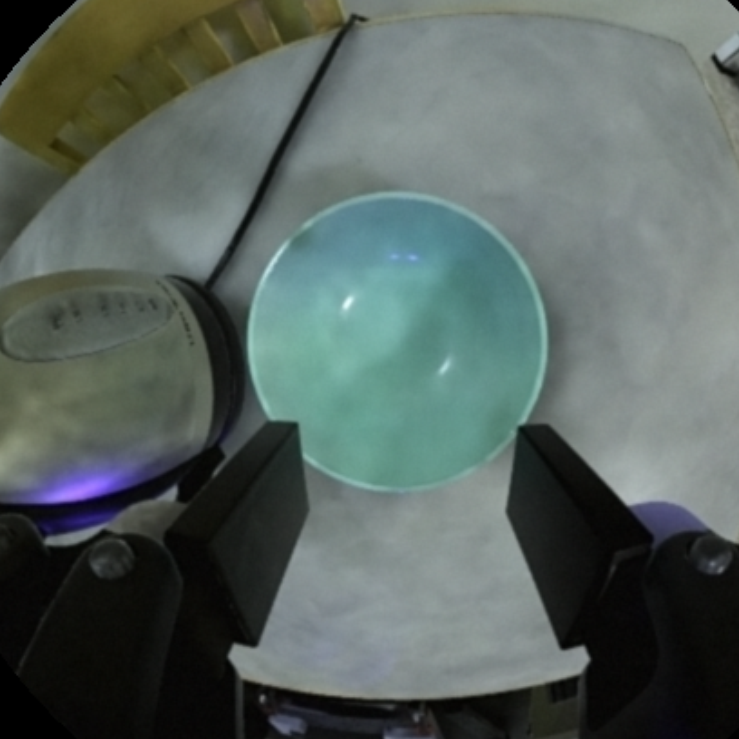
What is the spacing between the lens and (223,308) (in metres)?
0.241

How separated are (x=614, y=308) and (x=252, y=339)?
0.238m

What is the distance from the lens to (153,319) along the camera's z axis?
16.4 centimetres

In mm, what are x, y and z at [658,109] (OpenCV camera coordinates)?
(243, -231, 152)

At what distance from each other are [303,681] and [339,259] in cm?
51.4

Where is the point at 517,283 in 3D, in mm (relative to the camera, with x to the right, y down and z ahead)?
(72, -42, 151)

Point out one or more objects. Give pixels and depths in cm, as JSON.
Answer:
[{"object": "black power cord", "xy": [294, 122], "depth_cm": 20.7}, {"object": "mint green bowl", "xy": [406, 401], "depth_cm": 22.3}, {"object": "wooden chair", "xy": [317, 0], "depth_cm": 17.3}]

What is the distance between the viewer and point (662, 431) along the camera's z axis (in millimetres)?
198

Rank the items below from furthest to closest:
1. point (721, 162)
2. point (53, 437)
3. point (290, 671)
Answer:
point (290, 671), point (721, 162), point (53, 437)

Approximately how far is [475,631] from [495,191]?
39.1 centimetres

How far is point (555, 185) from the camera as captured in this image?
18.9cm

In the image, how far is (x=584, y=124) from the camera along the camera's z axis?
6.86 inches

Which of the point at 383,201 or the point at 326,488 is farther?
the point at 326,488

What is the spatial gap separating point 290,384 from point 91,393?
11.2 cm

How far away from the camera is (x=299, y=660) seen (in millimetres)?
309

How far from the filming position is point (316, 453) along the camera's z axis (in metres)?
0.177

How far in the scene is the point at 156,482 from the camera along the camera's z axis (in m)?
0.170

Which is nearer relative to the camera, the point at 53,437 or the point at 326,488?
the point at 53,437
